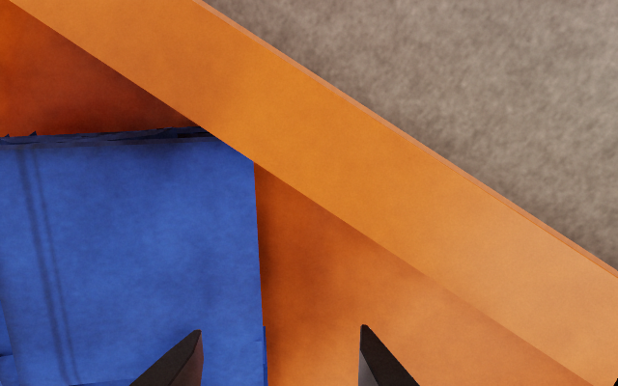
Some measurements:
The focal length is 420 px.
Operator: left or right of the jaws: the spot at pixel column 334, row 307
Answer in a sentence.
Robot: I'd say right.
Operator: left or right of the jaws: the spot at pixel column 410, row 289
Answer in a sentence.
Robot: I'd say right.
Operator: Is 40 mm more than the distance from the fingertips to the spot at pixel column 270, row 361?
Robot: No
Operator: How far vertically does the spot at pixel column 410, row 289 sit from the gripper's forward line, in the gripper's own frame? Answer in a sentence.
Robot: Offset is 2 mm up.
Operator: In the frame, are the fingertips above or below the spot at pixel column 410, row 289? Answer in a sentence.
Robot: In the frame, the fingertips are below the spot at pixel column 410, row 289.
